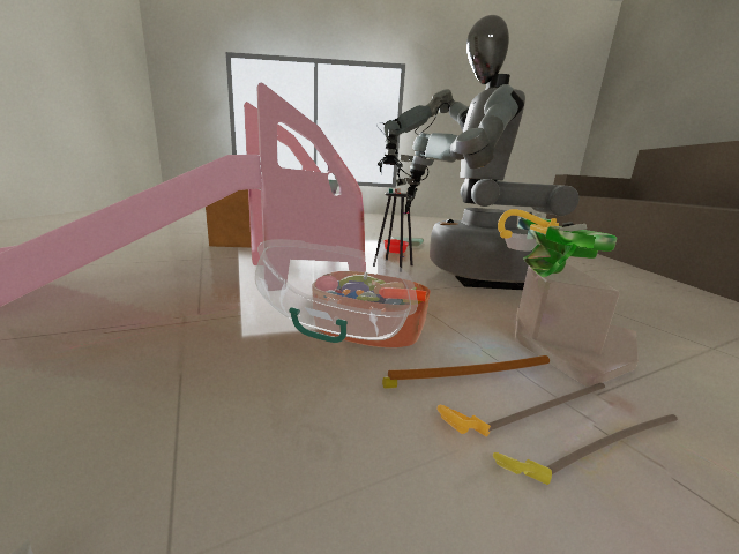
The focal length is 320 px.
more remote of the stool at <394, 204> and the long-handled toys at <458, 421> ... The stool.
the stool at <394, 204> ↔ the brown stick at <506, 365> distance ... 113 centimetres.
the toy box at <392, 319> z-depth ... 65 centimetres.
